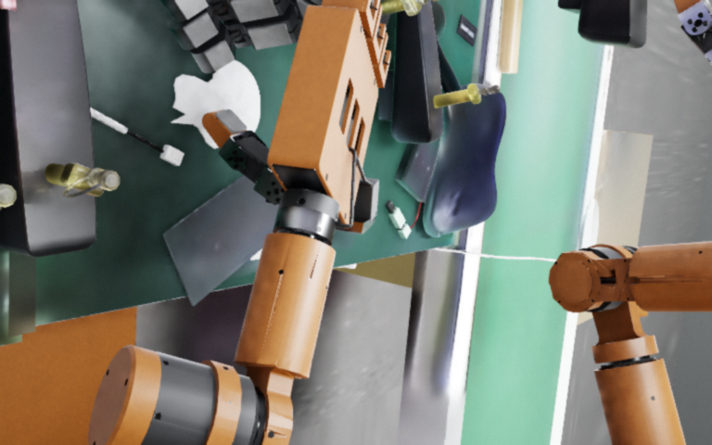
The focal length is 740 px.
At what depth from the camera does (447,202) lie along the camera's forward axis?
3.297ft

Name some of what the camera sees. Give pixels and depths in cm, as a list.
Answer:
- tan roll (513, 15): 104.2 cm

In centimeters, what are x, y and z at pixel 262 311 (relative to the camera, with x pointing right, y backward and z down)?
(-6.0, -47.6, 5.8)

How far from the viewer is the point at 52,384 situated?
1.144 metres

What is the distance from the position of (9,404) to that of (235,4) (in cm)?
79.3

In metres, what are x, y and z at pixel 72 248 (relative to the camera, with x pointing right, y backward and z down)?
(-0.191, -0.498, 0.018)

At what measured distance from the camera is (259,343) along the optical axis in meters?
0.468

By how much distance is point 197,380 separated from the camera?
0.433 m

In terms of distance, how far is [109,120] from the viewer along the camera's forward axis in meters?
0.580

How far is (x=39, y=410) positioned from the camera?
1.133 metres

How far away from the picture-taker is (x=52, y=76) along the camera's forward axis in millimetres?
491

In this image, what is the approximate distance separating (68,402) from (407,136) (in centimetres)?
71.9

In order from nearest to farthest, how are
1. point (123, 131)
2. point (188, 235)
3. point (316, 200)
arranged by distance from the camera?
point (316, 200) < point (123, 131) < point (188, 235)

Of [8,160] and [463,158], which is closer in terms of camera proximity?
[8,160]

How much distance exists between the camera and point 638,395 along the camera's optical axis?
85.4cm

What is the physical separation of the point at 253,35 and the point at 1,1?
208mm

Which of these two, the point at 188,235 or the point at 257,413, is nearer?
the point at 257,413

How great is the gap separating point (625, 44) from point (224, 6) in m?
0.340
